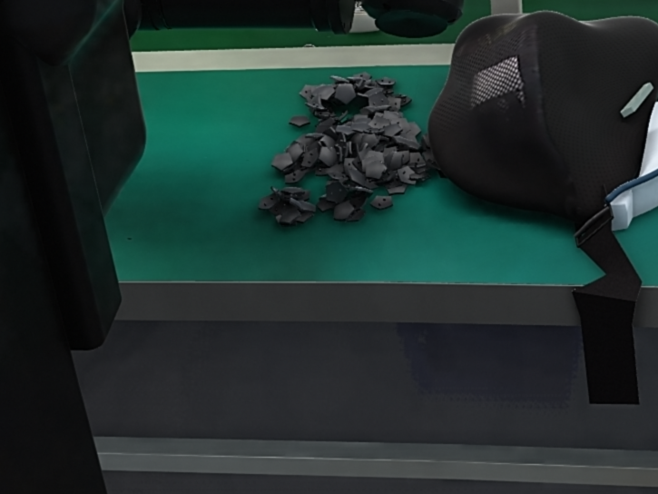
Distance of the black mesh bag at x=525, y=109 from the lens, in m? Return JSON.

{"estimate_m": 1.33}

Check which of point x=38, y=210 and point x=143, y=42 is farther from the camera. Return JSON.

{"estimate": "point x=143, y=42"}

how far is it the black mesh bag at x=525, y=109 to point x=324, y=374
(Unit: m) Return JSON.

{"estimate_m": 1.04}

